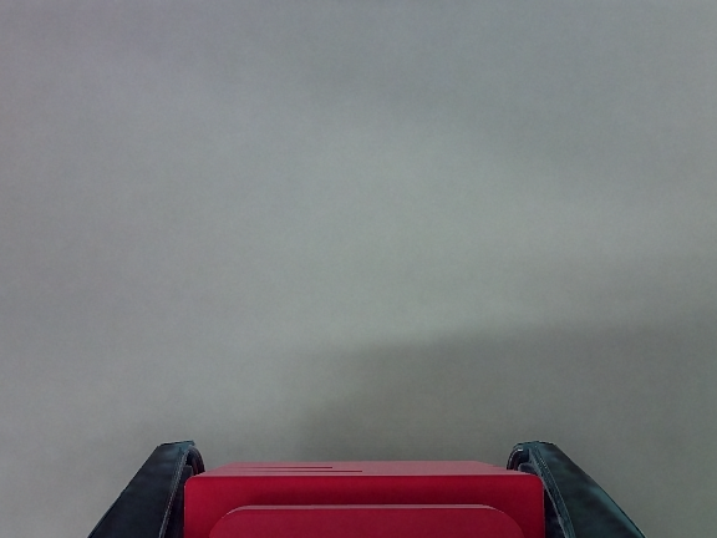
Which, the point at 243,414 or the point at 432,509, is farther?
the point at 243,414

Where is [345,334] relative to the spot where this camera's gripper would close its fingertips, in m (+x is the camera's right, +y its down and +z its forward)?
(-0.002, -0.009, 0.044)

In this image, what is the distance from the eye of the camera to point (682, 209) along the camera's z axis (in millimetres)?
152

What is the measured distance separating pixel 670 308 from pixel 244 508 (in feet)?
0.278

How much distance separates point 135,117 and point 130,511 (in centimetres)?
7.8

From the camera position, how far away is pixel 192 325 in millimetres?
148

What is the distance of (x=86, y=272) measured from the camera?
149 mm

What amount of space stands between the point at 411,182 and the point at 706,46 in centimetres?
4.9

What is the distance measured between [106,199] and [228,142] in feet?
0.065

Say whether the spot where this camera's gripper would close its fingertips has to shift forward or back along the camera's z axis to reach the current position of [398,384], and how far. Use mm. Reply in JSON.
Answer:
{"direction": "forward", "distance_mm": 43}

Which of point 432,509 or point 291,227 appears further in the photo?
point 291,227

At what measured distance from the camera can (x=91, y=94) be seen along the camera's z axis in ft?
0.503

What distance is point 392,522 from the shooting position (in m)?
0.086

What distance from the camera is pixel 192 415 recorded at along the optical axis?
0.146 m

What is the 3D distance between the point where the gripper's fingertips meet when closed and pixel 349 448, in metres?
0.042

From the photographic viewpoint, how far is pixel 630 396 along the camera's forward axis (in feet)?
0.484

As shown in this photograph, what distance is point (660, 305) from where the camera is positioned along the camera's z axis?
15.0 centimetres

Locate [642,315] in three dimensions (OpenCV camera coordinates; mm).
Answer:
(41, 7, 149)

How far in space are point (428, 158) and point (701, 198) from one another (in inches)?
1.59

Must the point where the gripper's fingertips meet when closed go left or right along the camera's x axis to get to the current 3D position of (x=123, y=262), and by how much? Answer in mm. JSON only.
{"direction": "left", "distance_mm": 35}

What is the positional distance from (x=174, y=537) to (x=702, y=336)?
0.296 feet

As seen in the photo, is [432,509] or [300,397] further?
[300,397]

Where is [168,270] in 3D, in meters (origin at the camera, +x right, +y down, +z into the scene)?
(-0.028, 0.000, 0.149)

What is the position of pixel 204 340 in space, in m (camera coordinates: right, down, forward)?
(-0.022, 0.010, 0.148)

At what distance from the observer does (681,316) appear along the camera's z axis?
14.9 cm
